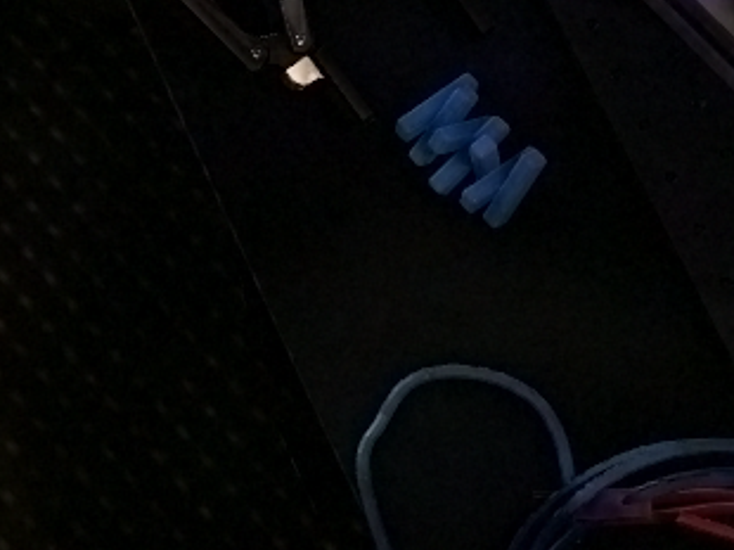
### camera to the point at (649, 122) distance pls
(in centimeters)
106.8 centimetres

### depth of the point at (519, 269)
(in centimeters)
106.1 centimetres

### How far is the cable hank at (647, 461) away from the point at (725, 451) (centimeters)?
3.1 centimetres

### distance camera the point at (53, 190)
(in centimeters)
180.9 centimetres

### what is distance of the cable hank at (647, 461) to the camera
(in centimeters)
99.8 centimetres

